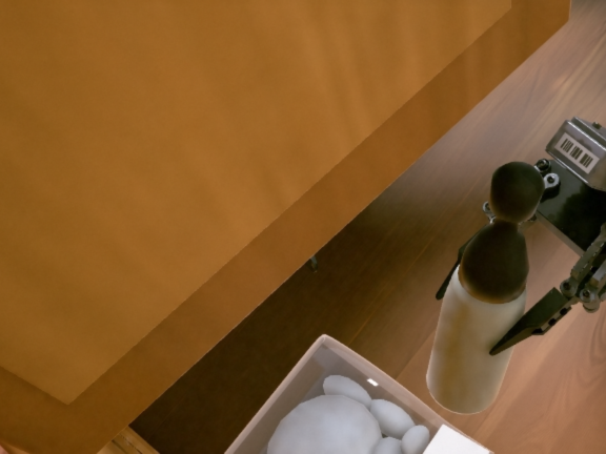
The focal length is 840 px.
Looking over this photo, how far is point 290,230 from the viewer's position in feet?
1.331

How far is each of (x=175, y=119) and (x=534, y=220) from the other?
0.356 meters

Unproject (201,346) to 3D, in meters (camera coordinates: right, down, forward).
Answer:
(-0.050, 0.059, 0.417)

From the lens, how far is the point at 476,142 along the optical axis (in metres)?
1.058

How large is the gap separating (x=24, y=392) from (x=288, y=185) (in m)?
0.140

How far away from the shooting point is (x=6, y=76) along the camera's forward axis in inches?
9.38

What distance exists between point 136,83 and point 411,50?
148mm

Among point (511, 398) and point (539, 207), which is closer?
point (539, 207)

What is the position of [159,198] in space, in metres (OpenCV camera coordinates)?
(-0.054, -0.011, 0.319)

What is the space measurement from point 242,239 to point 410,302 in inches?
24.64

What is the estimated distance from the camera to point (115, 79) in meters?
0.266

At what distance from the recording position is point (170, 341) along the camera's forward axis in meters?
0.394

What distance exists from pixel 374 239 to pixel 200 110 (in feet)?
2.414

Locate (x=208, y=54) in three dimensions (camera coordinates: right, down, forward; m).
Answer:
(-0.032, -0.059, 0.288)

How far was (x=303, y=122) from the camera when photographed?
1.158ft

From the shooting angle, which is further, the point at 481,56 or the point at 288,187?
the point at 481,56

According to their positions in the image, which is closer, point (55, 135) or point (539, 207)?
point (55, 135)

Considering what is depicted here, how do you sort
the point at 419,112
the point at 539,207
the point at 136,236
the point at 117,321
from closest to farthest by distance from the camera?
the point at 136,236 < the point at 117,321 < the point at 419,112 < the point at 539,207

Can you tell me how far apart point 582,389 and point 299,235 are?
1.938 ft

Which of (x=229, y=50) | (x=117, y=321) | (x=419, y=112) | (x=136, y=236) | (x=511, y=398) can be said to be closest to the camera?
(x=229, y=50)

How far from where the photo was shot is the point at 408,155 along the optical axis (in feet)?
1.444

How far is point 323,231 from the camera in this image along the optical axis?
42.9 cm

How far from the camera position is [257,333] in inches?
39.47
